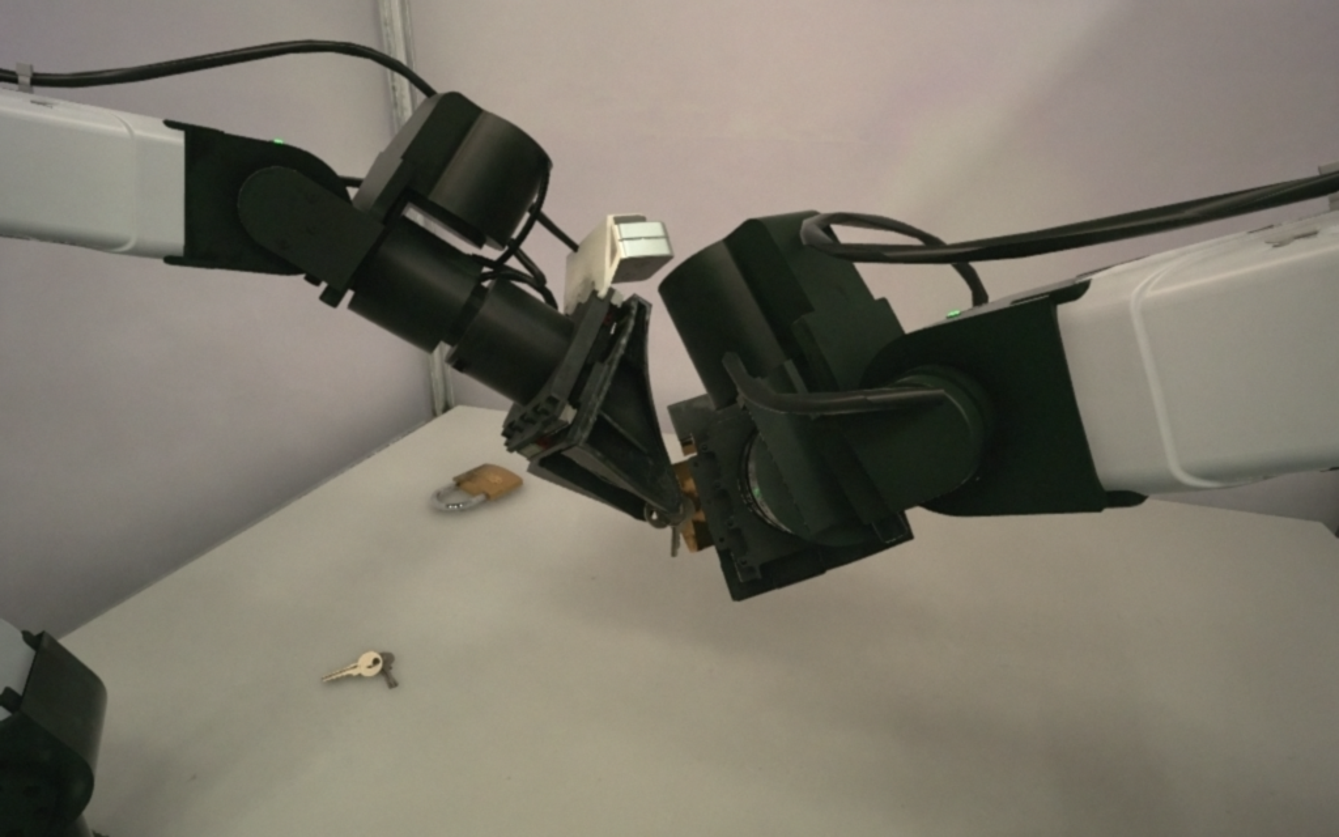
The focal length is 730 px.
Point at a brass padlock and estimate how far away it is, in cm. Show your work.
Pixel: (491, 487)
Edge pixels: (432, 505), (511, 472)
Apparent size = √((511 - 432)² + (505 - 472)²) = 86 px
True size ≈ 10.0 cm
Depth = focal length · true size / apparent size = 730 · 10.0 / 86 = 84.9 cm
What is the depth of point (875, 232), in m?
0.874
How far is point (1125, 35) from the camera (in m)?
0.732
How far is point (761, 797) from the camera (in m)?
0.473
